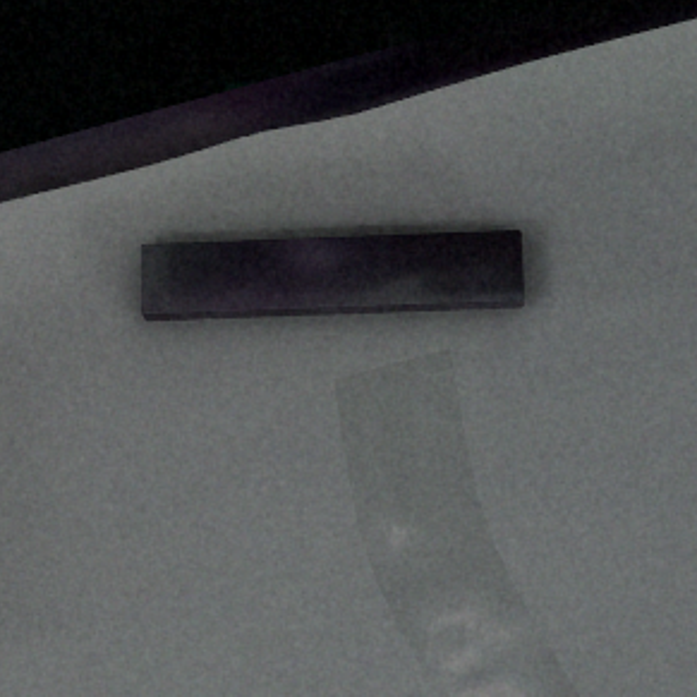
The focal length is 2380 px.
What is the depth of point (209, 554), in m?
1.73
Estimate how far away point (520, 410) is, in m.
1.75
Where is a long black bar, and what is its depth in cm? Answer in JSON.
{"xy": [211, 267], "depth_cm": 176.4}
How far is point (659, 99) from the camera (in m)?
1.80
